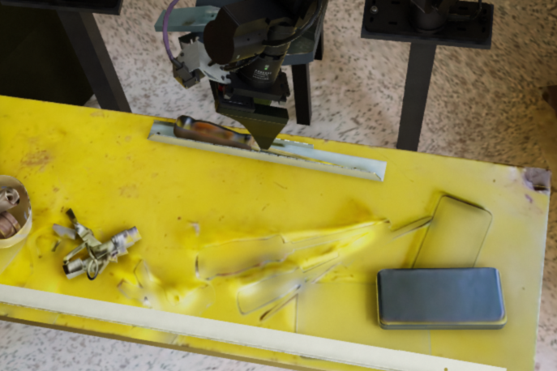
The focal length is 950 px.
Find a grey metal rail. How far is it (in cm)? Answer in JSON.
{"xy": [364, 169], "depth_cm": 145.4}
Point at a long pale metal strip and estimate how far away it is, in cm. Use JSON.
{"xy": [57, 301], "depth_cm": 140.4}
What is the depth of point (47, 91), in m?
2.003
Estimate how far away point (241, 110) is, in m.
1.262
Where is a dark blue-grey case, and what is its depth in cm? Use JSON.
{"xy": [431, 309], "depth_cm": 133.1}
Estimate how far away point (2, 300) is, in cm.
140.1
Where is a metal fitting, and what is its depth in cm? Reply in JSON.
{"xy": [71, 270], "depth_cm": 139.9}
